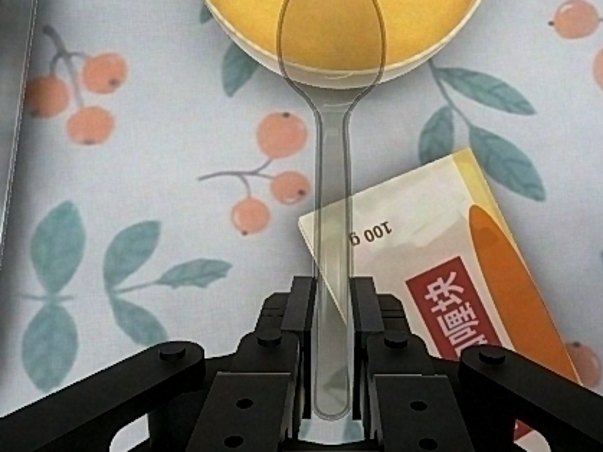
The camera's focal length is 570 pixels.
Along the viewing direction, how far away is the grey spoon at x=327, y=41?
Around 6.8 in.
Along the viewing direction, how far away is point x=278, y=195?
Around 10.0 in.
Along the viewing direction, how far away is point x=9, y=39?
Around 9.5 in.
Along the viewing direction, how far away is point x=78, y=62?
Around 10.3 in.
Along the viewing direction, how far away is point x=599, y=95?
Around 10.1 in.
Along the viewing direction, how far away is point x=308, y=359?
Around 4.9 in.
